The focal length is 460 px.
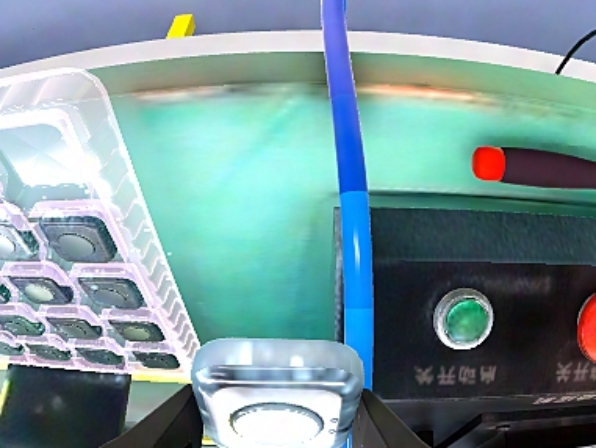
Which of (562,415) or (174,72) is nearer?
(174,72)

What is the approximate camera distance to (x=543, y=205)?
0.730ft

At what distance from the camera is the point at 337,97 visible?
0.159 metres

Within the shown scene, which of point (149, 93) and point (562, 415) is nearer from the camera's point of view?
point (149, 93)

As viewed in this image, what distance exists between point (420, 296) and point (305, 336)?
0.174 meters

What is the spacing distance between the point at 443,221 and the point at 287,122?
0.280 ft

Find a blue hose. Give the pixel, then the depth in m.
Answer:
(351, 146), 0.153 m

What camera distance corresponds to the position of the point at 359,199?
0.148 m

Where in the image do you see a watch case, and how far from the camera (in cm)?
(283, 378), 9.0 cm

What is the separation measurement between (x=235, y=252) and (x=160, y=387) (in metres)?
0.344

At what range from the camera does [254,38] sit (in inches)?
28.49

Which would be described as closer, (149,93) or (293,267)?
(149,93)

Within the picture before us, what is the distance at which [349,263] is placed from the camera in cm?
14.6

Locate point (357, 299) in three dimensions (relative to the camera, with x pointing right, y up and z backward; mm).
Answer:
(19, -24, -143)

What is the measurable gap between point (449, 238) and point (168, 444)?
163 mm

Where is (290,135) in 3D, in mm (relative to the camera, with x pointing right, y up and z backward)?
(-3, 38, -195)

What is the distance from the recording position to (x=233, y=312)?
1.075 feet

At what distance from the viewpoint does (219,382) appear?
91mm

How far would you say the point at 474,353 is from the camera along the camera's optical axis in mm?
203
